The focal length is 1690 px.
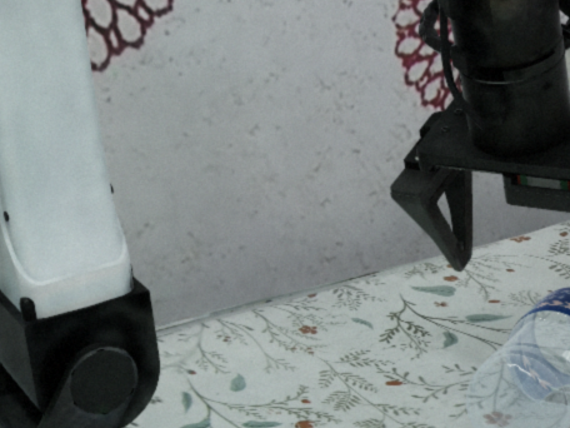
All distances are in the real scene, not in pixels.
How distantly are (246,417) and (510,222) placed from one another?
456 millimetres

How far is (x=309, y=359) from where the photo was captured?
1.104 m

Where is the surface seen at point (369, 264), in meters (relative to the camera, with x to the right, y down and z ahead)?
(0.067, 0.040, 1.341)

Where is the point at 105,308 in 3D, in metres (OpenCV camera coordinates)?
(-0.084, 0.044, 0.791)

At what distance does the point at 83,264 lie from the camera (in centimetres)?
78.4

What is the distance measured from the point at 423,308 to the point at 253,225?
16.0cm

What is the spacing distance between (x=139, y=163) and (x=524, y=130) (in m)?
0.386

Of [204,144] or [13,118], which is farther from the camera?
[204,144]

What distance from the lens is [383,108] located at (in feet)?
4.304

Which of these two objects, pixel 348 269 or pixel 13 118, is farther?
pixel 348 269

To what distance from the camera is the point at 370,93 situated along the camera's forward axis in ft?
4.269

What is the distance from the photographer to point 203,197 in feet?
4.067

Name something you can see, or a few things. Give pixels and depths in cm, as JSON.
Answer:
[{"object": "clear plastic bottle", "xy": [538, 398], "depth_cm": 94.6}]

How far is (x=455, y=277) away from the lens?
1.236 m

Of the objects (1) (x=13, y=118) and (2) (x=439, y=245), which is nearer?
(1) (x=13, y=118)

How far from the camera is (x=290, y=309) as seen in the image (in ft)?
3.887

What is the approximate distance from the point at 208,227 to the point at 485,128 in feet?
1.315

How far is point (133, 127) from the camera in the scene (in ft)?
3.909
